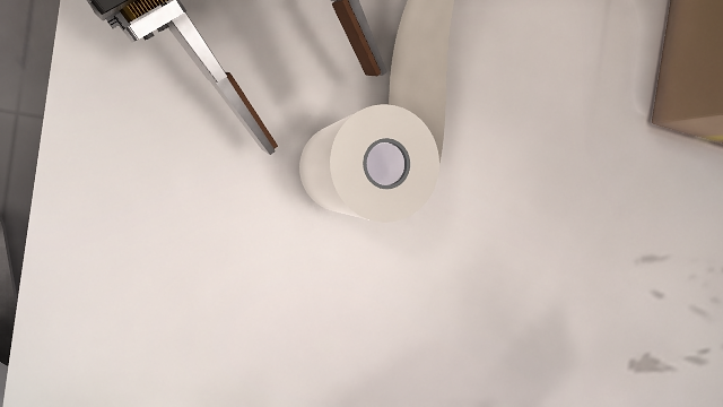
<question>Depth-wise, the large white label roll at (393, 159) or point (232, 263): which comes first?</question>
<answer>large white label roll at (393, 159)</answer>
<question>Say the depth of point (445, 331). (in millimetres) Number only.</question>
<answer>346</answer>
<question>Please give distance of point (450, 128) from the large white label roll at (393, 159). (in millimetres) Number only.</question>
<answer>106</answer>
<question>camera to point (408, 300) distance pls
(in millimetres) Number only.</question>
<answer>334</answer>
